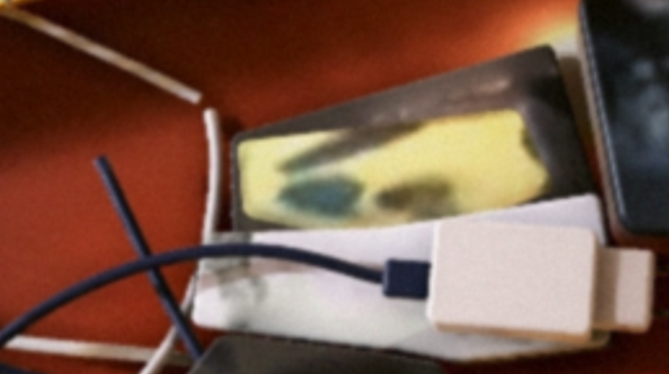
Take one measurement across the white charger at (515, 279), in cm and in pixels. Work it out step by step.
Actual size ≈ 6.1 cm
Edges: (431, 273), (652, 291)
Size in pixels = √((652 − 431)² + (291 − 273)²) = 222 px
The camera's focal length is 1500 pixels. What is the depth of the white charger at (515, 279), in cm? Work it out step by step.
Depth = focal length × actual size / size in pixels = 1500 × 6.1 / 222 = 41.2 cm
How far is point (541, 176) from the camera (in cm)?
44.6
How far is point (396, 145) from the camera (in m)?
0.45
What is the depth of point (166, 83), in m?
0.46
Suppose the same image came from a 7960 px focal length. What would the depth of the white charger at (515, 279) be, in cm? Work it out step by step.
Depth = focal length × actual size / size in pixels = 7960 × 6.1 / 222 = 218.7 cm
